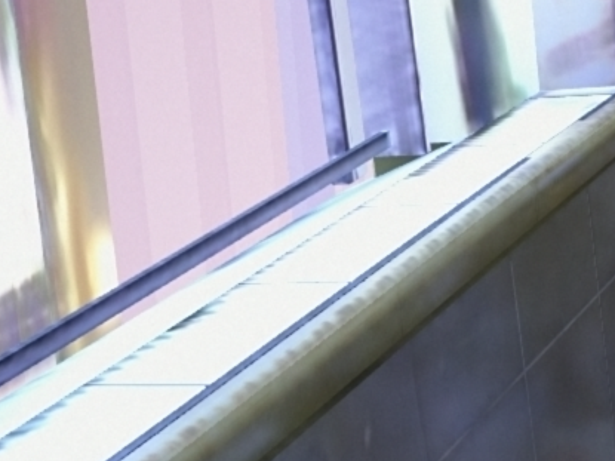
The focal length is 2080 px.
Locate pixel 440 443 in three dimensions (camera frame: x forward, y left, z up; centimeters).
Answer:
(74.6, -4.8, -7.7)

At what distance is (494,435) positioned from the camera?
0.796 m

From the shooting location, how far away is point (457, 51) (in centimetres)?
107.8

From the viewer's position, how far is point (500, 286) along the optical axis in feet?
2.652

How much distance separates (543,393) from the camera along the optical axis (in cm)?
85.0

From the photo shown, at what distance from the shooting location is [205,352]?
666 mm

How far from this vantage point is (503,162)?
890 mm

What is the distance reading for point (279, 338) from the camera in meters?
0.671

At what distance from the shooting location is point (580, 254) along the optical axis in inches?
35.48

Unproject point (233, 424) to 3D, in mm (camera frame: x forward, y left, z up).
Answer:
(611, 22, -57)

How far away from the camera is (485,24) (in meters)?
1.067

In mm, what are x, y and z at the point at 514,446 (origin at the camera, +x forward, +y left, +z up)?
(817, -82, -85)
